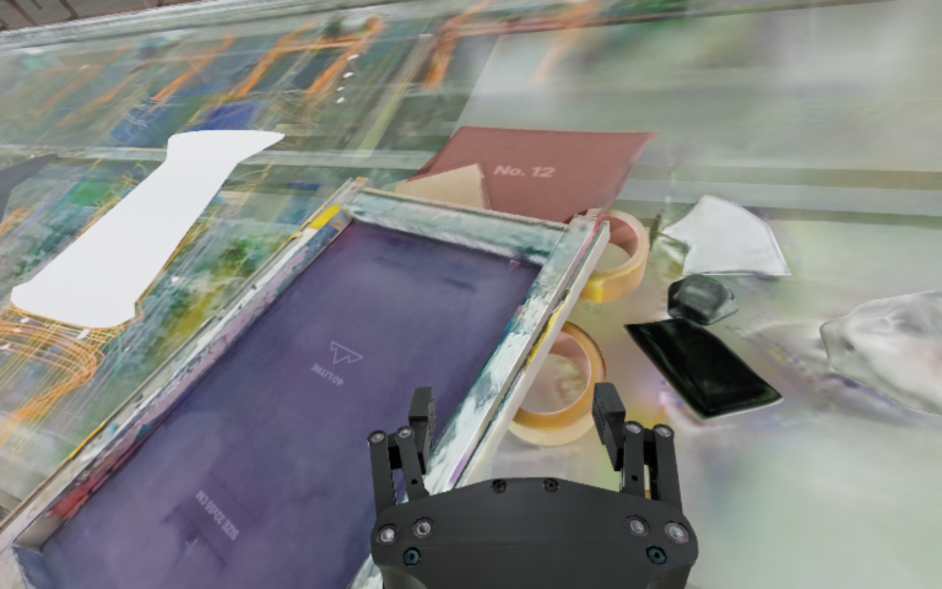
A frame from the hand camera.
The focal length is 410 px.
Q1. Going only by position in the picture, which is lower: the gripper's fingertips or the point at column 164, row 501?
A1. the point at column 164, row 501

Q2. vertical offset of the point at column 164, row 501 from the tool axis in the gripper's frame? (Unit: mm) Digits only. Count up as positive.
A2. -223

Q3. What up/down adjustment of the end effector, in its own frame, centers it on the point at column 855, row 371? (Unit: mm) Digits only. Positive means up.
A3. -89

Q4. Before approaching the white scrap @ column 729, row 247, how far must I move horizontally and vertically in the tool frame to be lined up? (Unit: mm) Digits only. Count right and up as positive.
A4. [259, -31]

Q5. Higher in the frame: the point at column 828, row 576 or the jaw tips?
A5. the jaw tips

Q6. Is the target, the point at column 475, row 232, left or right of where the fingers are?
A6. left

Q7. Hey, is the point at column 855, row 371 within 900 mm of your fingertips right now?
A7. yes

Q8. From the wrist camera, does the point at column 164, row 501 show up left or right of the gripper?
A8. left

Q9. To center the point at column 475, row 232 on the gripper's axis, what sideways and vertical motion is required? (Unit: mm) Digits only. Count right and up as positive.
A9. [-22, -20]

